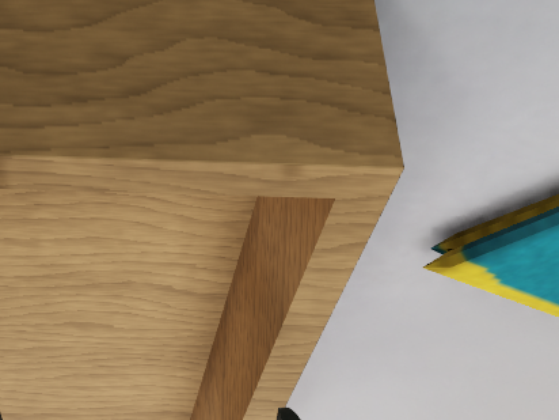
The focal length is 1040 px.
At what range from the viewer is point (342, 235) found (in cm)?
16.0

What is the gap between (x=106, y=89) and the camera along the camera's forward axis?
5.69 inches

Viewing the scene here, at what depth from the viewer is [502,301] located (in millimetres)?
273

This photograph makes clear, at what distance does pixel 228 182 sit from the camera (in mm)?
145

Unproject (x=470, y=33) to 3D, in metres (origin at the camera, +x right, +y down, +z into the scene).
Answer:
(0.033, -0.030, 0.184)

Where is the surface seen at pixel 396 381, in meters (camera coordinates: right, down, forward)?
(0.035, 0.051, 0.313)

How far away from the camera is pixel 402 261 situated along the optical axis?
0.251 metres

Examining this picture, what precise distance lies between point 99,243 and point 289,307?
0.201 ft

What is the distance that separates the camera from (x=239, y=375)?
229mm

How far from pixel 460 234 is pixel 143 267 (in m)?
0.072

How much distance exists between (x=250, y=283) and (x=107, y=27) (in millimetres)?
82

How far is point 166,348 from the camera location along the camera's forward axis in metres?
0.272

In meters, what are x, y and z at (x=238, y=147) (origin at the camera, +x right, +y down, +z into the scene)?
(-0.006, -0.009, 0.143)

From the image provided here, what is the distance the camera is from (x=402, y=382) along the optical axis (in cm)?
31.4

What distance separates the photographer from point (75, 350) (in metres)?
0.268
